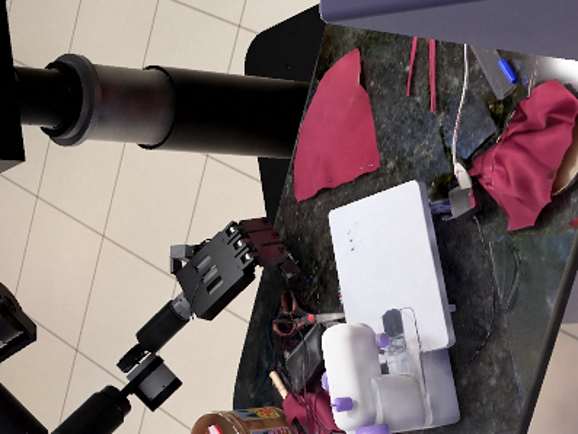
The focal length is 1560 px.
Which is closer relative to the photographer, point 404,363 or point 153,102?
point 404,363

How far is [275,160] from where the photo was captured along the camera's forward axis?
11.266ft

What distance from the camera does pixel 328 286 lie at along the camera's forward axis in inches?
105.75

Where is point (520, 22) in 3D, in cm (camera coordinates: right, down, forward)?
(20.7, -17.3, 139.3)

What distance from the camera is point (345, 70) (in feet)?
8.739

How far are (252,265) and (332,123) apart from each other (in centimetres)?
28.3

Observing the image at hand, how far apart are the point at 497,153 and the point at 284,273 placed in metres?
0.508

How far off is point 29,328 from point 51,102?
460 mm

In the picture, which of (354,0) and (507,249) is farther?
(507,249)

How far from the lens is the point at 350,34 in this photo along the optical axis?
2661mm

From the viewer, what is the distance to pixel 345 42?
2668mm

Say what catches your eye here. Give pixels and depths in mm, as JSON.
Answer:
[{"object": "pink fan shaped fabric", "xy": [334, 147], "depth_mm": 2680}, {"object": "crumpled pink-red cloth", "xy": [527, 179], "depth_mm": 2342}, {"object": "white sewing machine table", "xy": [417, 280], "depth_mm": 2448}]

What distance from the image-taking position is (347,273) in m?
2.562

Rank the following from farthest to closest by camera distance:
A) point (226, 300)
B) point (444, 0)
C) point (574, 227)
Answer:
point (226, 300) > point (574, 227) > point (444, 0)

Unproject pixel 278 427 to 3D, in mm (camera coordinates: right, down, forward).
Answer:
(-18, 365, 2710)

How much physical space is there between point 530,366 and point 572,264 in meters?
0.172

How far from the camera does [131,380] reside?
107.25 inches

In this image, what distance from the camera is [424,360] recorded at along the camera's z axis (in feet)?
8.009
